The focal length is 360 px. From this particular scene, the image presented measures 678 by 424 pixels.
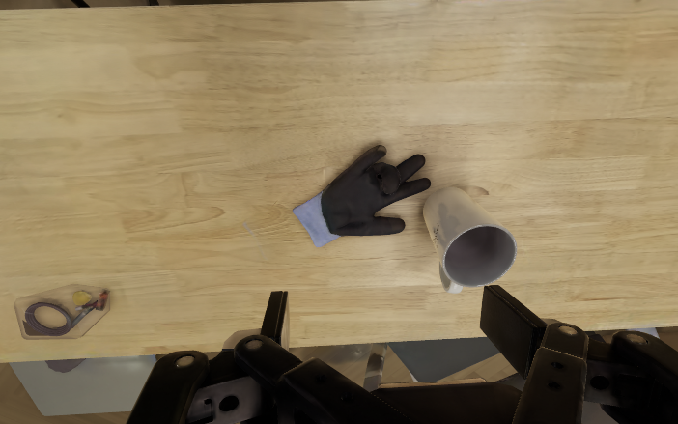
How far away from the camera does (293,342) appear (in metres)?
0.618

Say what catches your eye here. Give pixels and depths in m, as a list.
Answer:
- white mug (475, 254): 0.460 m
- black glove (344, 198): 0.489 m

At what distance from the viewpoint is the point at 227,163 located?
18.79 inches

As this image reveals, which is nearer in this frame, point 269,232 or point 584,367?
point 584,367

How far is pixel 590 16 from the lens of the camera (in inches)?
16.28

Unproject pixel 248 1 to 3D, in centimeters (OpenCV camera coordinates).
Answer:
(-24.1, -56.3, 98.6)

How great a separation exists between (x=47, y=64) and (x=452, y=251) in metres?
0.532

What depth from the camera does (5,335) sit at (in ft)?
1.944

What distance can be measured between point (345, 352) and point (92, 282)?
1.204 metres

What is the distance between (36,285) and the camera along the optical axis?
552 mm

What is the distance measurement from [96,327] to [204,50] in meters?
0.476

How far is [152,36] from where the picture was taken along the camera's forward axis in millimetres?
411

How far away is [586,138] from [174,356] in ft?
1.798

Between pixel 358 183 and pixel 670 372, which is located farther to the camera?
pixel 358 183

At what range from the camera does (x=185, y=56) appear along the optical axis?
421mm

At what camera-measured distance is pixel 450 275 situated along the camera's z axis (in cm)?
41.4

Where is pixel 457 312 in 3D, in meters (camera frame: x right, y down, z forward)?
(0.200, 0.170, 0.600)

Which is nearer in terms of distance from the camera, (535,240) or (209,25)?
(209,25)
